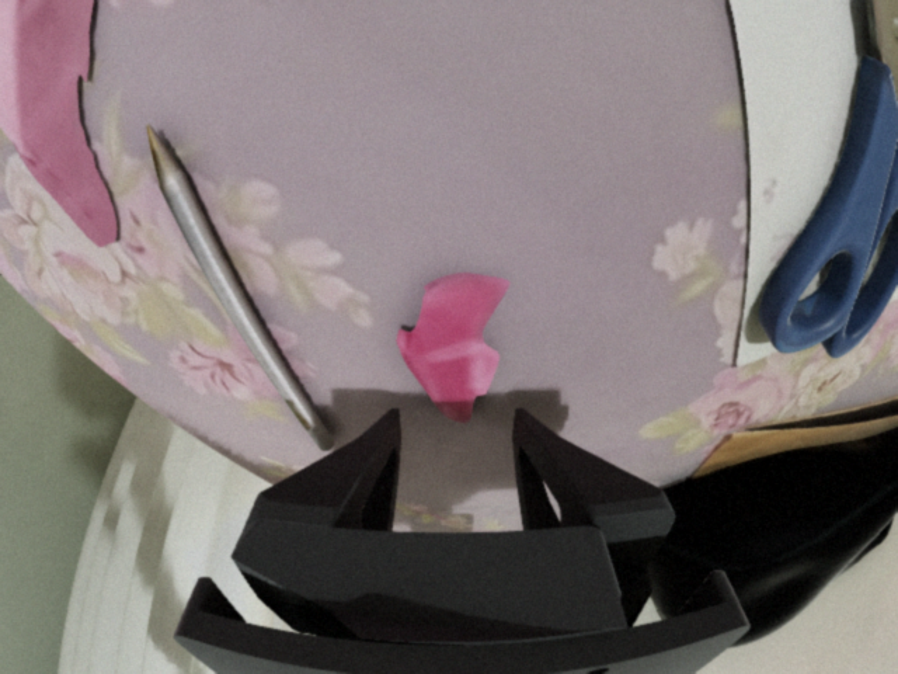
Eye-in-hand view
> Tell me if the tool tip is pointed at the spot at (341, 406) with no more than 1 in of miss.
no
> displacement to the spot at (646, 357), fingertip origin, gripper axes
Use a full sentence.
From the current fingertip position, the spot at (646, 357) is reached by moving 2.9 in right, 0.9 in up and 0.3 in forward.
> Up or down, going by the wrist camera, to point the end effector at the spot at (865, 343)? Use a full sentence.
Seen from the hand camera, aiming at the spot at (865, 343) calls for a shift up.
